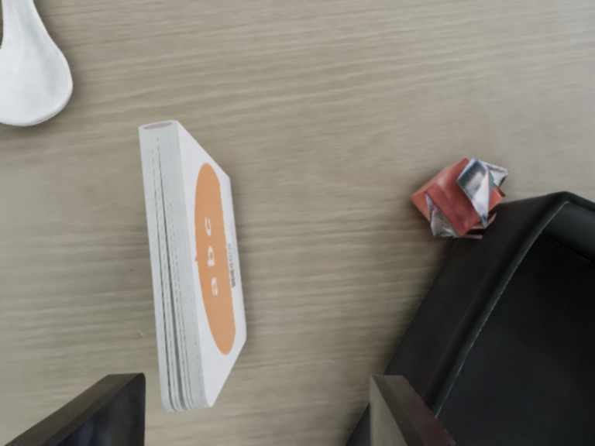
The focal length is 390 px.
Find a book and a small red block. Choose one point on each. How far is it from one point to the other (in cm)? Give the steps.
Book: pixel (181, 200), depth: about 11.8 cm
Small red block: pixel (449, 204), depth: about 19.2 cm
Offset in the image plane: about 11.1 cm
Depth offset = 19.2 - 11.8 = 7.4 cm
Straight-line distance = sqrt(offset in the image plane^2 + depth offset^2) = sqrt(11.1^2 + 7.4^2) = 13.3 cm
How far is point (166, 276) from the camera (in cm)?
11.7
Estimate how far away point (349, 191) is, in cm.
22.0
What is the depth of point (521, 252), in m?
0.154
